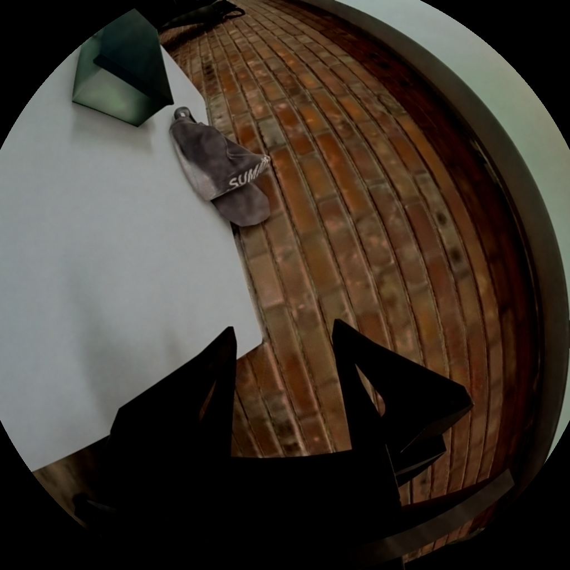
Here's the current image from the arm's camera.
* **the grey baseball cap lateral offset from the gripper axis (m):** 0.090 left
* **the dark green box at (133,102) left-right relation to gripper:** left
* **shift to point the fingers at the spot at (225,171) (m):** 0.083 left, 0.079 up
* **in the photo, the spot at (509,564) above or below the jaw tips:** below
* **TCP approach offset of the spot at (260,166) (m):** 0.312
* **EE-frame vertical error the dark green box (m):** 0.190 up
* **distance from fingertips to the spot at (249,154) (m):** 0.358
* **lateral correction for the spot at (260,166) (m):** 0.026 left
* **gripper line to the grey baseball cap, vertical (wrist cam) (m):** 0.088 up
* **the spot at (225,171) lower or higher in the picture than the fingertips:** higher
